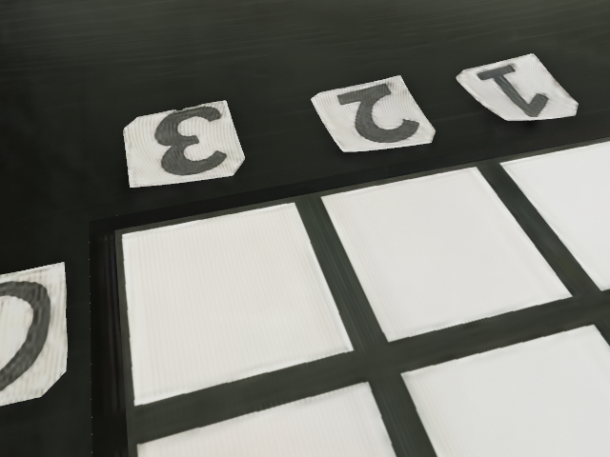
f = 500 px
**If I'm looking through this camera, how far away is the surface at (x=434, y=161), in cm?**
27.4 centimeters

**Pick the farther one: the label @ (x=350, y=110) or the surface at (x=505, y=11).**
the surface at (x=505, y=11)

**What distance separates the surface at (x=76, y=292) from the camera, in cm?**
21.2 centimeters

**What's the camera's distance to the surface at (x=520, y=181), in cm?**
26.6 centimeters

**Which is at a greater distance from the camera, the surface at (x=608, y=117) or the surface at (x=379, y=209)?**
the surface at (x=608, y=117)

**What's the camera depth reading for the surface at (x=161, y=133), in cm?**
27.8 centimeters

**how far is the label @ (x=350, y=110) from the surface at (x=505, y=11) in real life
(in cm)**
18.1 centimeters

**Estimate the true distance between the surface at (x=434, y=161) and the surface at (x=161, y=133). (in cm)**
15.1 centimeters

